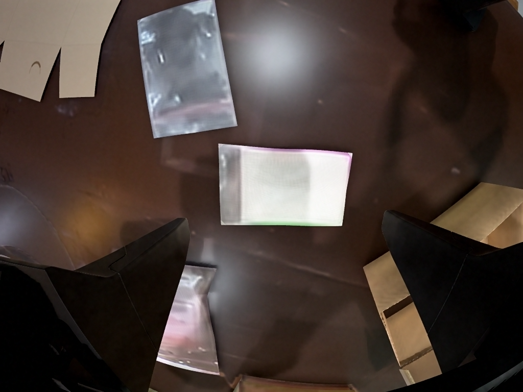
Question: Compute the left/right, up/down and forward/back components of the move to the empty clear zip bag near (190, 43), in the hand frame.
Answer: About 2.0 inches to the left, 3.4 inches up and 1.9 inches forward.

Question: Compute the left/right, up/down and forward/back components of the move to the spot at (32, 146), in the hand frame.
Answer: About 7.2 inches to the left, 1.4 inches up and 1.7 inches forward.

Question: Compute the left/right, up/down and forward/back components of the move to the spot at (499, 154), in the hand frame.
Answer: About 7.0 inches to the right, 1.2 inches up and 1.8 inches forward.

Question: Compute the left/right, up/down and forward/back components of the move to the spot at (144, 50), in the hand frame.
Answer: About 3.1 inches to the left, 3.3 inches up and 1.9 inches forward.

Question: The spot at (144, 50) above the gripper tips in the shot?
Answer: Yes.

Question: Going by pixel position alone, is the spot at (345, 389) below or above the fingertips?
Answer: The spot at (345, 389) appears below the fingertips in the photo.

